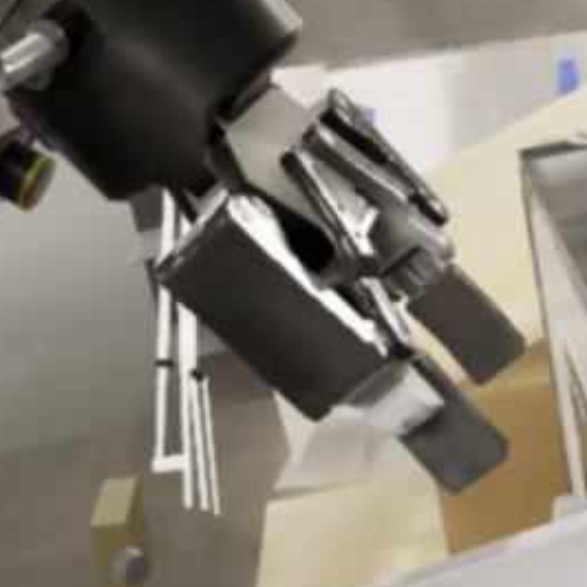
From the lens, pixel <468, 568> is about 357 millimeters away.
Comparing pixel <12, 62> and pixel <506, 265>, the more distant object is pixel <506, 265>.
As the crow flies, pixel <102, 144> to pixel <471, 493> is 681 millimeters.
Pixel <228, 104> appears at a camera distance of 371 millimeters.
